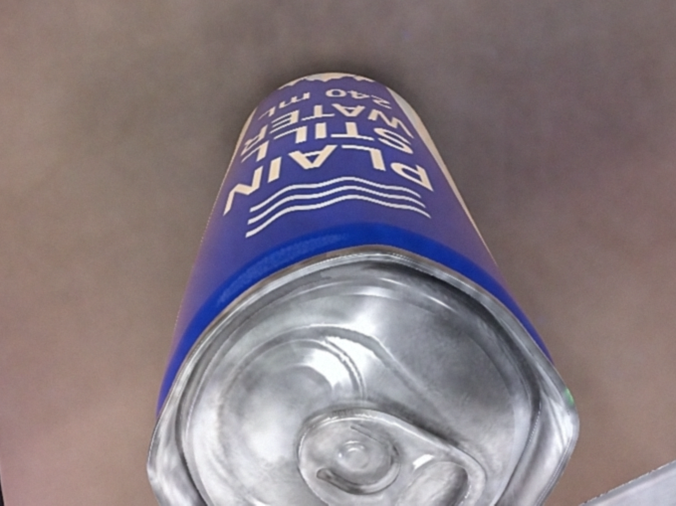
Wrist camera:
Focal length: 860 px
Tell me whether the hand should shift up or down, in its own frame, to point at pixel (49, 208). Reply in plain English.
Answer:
For pointing at pixel (49, 208), the required vertical shift in the tool frame is down.
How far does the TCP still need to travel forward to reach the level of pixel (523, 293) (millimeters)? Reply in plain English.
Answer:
Only counting the approach direction, pixel (523, 293) is forward of the fingertip plane by 130 mm.
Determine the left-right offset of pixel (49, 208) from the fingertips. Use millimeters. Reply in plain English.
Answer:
The off-center distance of pixel (49, 208) from the gripper centerline is 80 mm left.
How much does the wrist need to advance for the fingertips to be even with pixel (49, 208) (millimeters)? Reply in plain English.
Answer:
The forward offset of pixel (49, 208) from the gripper's fingertips along the approach axis is 129 mm.
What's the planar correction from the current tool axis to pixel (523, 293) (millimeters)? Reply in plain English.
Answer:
The sideways and vertical offset from the gripper's axis to pixel (523, 293) is 51 mm right and 37 mm down.
